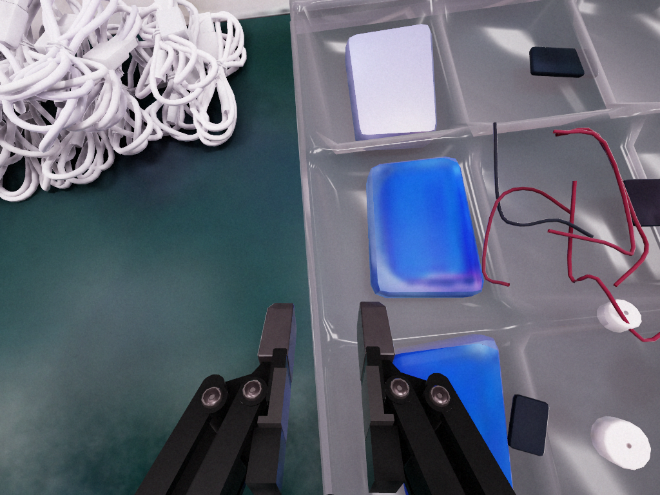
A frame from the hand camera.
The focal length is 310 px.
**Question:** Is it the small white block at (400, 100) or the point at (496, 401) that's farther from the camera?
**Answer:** The small white block at (400, 100)

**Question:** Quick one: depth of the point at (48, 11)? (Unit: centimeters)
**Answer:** Around 15.2 cm

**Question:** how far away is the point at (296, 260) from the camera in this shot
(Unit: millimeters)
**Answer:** Around 178 mm

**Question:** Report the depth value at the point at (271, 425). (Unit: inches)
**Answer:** Around 2.9 in

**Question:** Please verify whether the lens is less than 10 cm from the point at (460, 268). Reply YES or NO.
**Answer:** NO

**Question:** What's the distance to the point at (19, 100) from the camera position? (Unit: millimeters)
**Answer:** Around 138 mm

